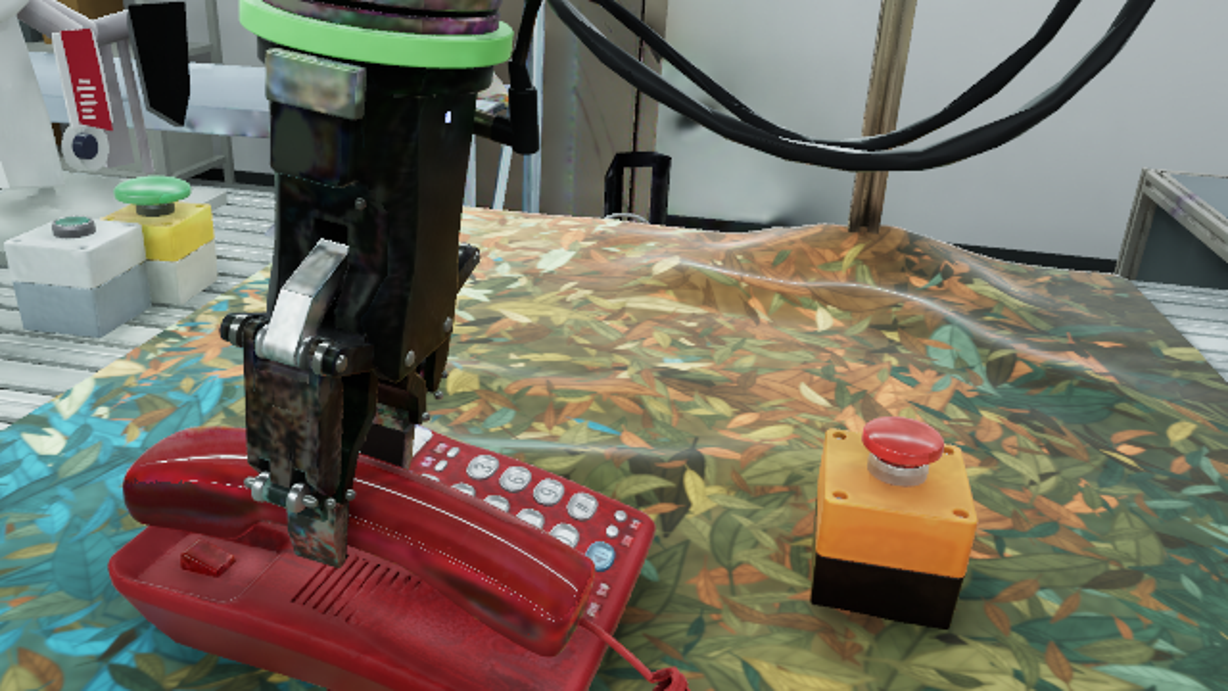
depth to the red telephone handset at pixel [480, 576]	0.371 m
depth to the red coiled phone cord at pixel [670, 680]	0.368 m
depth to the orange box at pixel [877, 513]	0.467 m
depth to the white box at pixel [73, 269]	0.727 m
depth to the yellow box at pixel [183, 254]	0.808 m
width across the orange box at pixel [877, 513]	0.077 m
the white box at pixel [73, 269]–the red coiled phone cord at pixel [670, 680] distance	0.580 m
